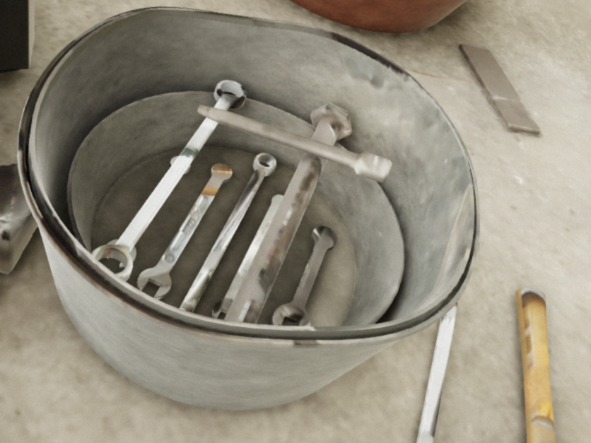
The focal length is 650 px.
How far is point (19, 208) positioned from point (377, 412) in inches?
13.34

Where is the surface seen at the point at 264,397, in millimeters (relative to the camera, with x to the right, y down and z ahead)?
(-23, 130, 483)

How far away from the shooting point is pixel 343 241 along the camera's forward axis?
24.92 inches

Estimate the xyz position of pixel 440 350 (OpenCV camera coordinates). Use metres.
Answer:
(0.133, 0.118, 0.591)

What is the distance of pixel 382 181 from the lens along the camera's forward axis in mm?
552

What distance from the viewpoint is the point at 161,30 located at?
567 mm

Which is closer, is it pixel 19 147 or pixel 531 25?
pixel 19 147

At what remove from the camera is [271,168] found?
647 millimetres

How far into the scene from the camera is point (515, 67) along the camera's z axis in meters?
0.95

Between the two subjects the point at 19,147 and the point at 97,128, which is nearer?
the point at 19,147

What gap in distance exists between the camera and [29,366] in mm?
487

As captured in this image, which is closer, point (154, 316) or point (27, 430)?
point (154, 316)

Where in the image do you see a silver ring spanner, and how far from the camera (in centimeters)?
[195, 293], 54.0 centimeters

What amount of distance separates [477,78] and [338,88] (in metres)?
0.35

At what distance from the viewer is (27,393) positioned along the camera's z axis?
0.47m

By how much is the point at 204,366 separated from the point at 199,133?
0.23 metres

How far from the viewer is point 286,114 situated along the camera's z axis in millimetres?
640

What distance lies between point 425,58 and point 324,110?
13.62 inches
